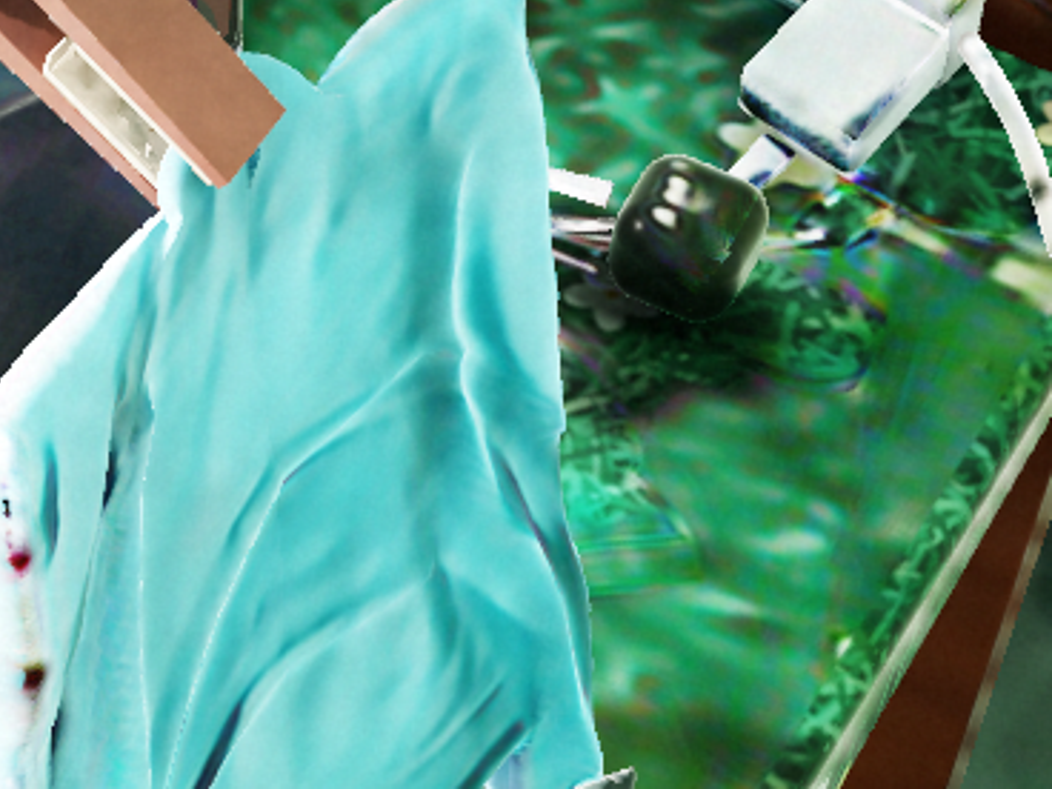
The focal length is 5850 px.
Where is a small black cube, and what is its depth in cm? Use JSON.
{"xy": [701, 235], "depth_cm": 172.4}
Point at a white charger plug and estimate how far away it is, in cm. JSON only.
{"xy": [830, 87], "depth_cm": 177.7}
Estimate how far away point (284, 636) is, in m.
1.24
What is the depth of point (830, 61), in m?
1.78
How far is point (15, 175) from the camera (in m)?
1.65
